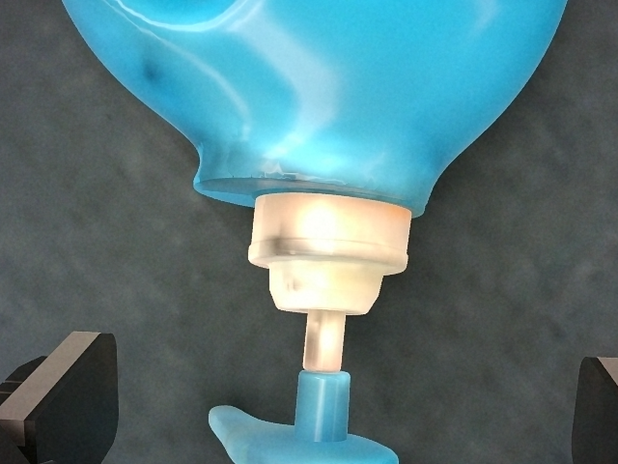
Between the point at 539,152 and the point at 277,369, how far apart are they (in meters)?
0.10

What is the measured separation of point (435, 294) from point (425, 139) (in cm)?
6.5

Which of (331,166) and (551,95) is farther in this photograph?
(551,95)

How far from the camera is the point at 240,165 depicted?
166 mm

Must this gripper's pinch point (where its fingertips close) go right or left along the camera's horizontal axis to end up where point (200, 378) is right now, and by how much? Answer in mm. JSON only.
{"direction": "left", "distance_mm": 37}

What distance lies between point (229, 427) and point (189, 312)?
0.125ft

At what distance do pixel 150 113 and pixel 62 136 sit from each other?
0.03 m

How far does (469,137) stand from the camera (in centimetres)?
18.2

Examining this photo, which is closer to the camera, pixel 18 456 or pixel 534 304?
pixel 18 456

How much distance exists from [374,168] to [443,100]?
0.02 meters

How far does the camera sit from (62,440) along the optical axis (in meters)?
0.12

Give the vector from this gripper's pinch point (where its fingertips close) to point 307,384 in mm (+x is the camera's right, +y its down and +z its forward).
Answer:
(-7, 5, 24)

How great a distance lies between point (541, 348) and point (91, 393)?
13.1 centimetres

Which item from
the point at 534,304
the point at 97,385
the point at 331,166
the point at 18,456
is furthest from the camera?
the point at 534,304

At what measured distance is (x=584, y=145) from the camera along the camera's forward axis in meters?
0.23

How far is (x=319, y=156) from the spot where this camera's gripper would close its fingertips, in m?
0.04

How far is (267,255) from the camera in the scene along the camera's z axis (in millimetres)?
174

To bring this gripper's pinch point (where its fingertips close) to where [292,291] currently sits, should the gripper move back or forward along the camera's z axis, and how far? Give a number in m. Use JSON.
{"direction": "forward", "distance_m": 0.021}

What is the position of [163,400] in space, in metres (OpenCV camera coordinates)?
(-0.040, 0.047, 0.223)

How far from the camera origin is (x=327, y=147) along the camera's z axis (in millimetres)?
163

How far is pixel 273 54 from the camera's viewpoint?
16.0cm

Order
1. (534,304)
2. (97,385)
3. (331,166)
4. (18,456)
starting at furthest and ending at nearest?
(534,304), (331,166), (97,385), (18,456)

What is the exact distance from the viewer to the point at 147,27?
0.538 ft

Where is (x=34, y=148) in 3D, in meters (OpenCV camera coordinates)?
(-0.079, -0.024, 0.232)

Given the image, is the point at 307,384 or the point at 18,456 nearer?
the point at 18,456

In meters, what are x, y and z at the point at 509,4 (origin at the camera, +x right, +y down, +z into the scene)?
(0.042, -0.048, 0.168)

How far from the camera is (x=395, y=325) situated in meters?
0.22
